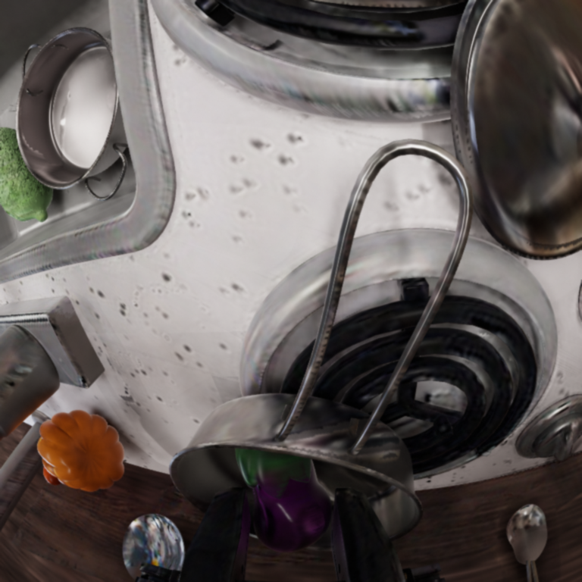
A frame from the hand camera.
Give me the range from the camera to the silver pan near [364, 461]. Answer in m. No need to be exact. 0.07
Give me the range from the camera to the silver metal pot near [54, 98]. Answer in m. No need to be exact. 0.13
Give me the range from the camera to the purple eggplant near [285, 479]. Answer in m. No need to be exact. 0.08
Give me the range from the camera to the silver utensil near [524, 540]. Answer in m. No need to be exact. 0.09
